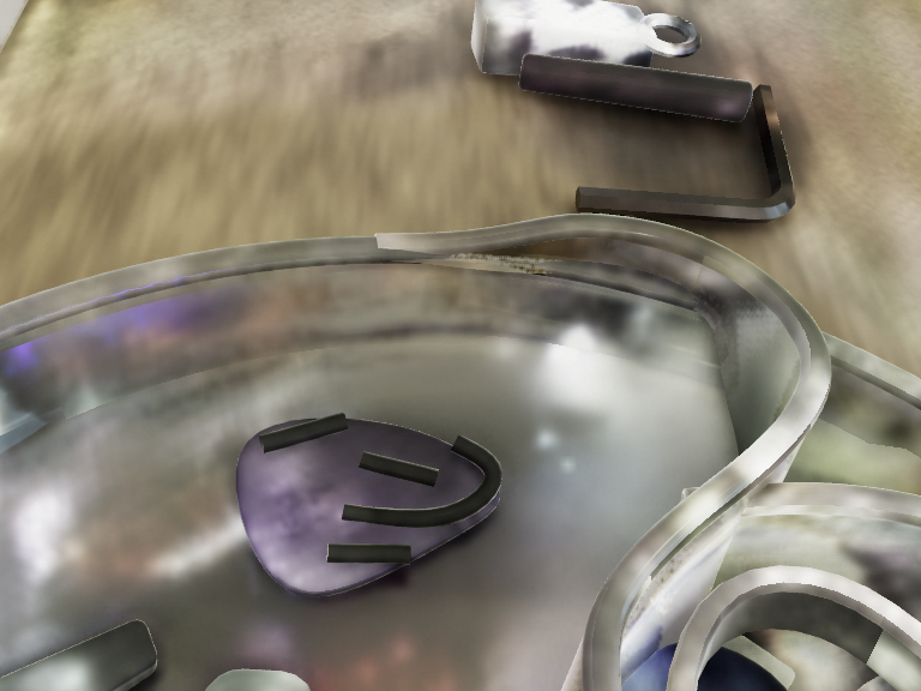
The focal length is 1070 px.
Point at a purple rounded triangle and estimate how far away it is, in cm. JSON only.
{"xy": [298, 511], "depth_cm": 19.9}
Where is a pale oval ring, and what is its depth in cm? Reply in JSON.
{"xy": [883, 629], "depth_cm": 17.4}
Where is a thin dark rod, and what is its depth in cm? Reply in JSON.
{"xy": [616, 205], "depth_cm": 29.8}
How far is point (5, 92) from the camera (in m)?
0.314
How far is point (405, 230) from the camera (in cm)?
28.8
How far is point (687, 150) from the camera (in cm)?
32.9
